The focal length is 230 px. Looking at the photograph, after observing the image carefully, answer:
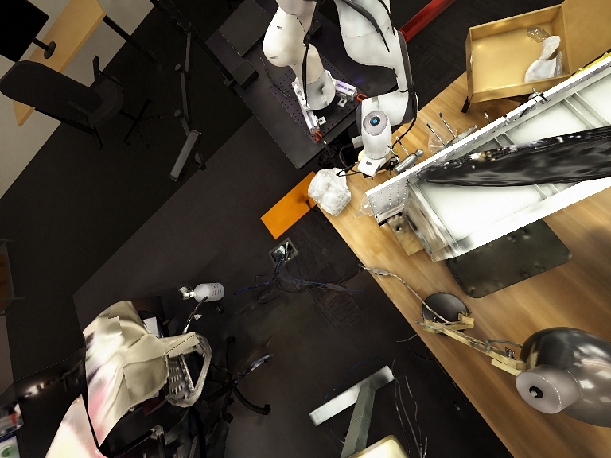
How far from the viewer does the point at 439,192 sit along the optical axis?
57.1 centimetres

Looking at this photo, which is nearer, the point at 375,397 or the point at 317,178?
the point at 317,178

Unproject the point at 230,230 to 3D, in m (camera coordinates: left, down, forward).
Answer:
(0.696, 0.011, 2.168)

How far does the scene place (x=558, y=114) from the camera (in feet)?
1.680

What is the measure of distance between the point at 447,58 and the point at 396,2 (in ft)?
2.354

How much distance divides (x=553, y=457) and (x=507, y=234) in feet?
2.200

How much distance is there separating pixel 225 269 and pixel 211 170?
101.5 centimetres

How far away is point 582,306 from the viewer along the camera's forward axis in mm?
728

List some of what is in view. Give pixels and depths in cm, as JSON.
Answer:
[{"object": "hammer", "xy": [414, 157], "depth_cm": 61.3}, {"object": "peg board", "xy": [574, 107], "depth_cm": 49.4}, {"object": "desk lamp", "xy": [582, 376], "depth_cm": 36.1}]

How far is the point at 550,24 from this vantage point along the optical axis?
2.456 feet

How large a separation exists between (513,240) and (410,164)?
461 millimetres

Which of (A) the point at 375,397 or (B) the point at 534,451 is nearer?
(B) the point at 534,451

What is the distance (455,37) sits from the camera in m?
1.723

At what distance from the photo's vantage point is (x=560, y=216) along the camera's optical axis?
2.563 ft

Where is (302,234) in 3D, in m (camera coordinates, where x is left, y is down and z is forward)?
(0.023, 0.042, 1.904)

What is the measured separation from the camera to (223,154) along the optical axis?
2.345 metres

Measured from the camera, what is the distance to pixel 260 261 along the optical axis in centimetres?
200.3
